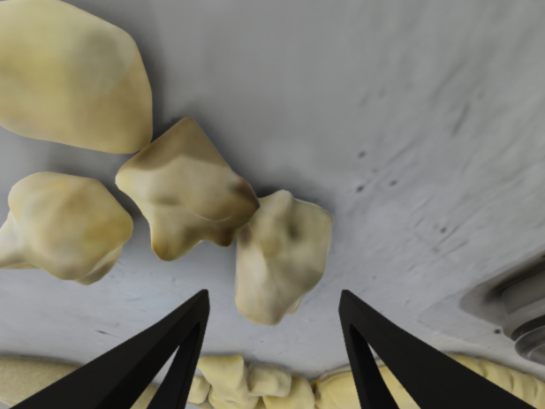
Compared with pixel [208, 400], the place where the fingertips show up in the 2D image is higher.
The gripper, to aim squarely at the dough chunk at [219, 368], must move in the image down.
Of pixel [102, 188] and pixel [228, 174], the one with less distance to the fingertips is pixel [228, 174].
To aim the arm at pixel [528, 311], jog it 17 cm right and 3 cm down.
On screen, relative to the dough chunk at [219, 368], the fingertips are higher.
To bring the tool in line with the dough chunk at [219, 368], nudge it left.
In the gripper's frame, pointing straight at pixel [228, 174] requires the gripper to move up.
